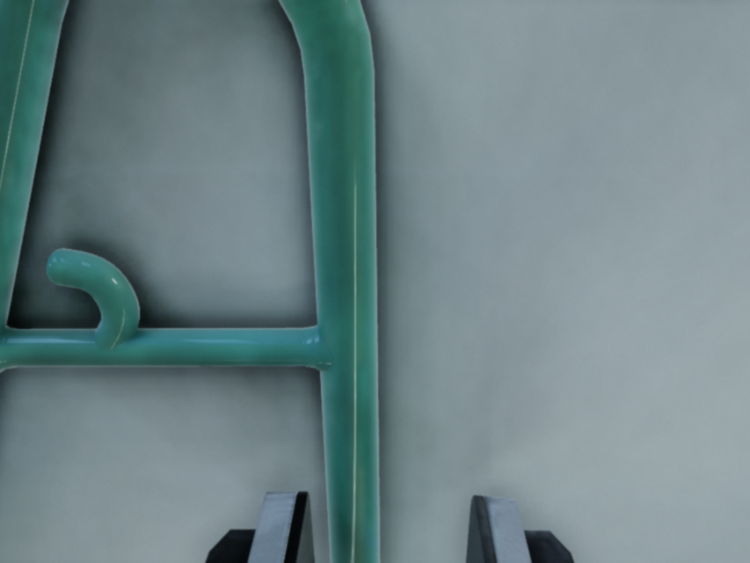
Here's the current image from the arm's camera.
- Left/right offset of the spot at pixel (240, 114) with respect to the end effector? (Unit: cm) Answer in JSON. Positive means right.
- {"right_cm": -2.0}
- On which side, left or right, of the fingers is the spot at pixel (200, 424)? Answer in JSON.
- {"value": "left"}
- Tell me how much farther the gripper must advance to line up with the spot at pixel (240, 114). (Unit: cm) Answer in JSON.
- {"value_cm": 0.8}
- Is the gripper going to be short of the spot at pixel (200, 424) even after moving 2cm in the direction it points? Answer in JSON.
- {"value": false}
